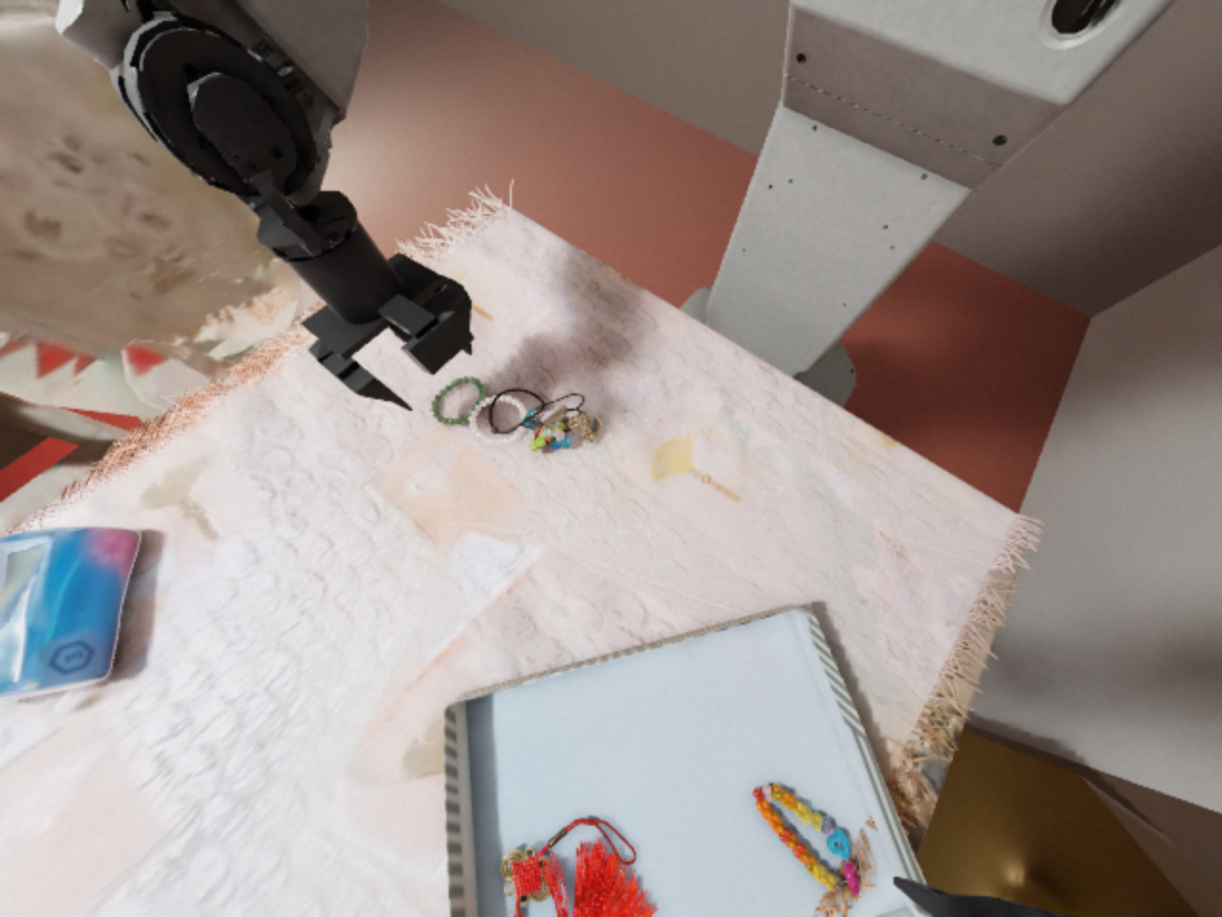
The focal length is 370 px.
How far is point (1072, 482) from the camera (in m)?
1.100
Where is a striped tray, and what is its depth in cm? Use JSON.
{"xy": [680, 707], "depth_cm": 33.3}
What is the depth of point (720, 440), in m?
0.426
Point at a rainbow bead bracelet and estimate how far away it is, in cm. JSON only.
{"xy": [814, 866], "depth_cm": 29.0}
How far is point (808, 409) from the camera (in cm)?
44.4
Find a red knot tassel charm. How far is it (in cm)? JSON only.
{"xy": [533, 879], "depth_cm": 28.4}
